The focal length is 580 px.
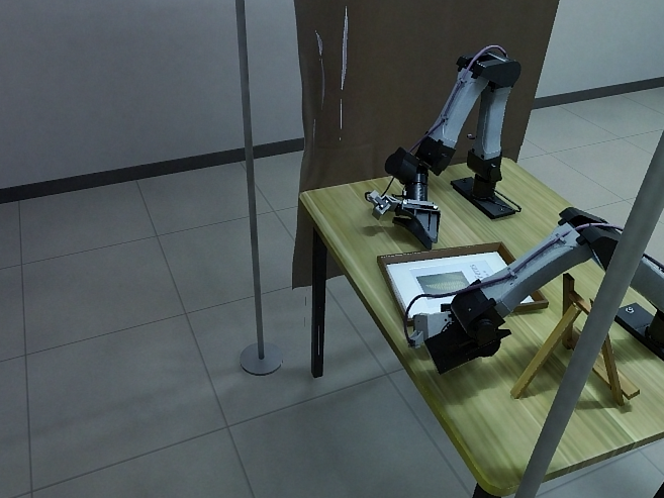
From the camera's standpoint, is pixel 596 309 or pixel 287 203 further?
pixel 287 203

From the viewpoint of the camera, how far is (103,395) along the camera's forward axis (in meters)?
1.97

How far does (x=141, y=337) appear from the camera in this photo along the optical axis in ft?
7.23

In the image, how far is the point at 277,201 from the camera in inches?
120.25

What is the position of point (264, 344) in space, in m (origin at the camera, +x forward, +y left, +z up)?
(2.180, 0.259, -0.366)

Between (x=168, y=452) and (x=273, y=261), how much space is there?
1047mm

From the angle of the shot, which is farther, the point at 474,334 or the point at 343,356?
the point at 343,356

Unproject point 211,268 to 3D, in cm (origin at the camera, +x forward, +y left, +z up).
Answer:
(257.3, 54.1, -8.7)

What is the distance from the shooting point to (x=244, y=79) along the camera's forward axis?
1.51 meters

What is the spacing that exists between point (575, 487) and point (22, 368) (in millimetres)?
1913

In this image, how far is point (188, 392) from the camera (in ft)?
6.55

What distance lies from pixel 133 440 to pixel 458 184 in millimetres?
1298

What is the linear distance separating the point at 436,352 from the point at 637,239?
0.57 metres

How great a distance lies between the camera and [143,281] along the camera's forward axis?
2.48 metres

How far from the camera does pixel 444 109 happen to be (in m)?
1.44

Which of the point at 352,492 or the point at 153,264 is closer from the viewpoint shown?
the point at 352,492

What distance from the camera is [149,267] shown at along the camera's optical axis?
256.4cm
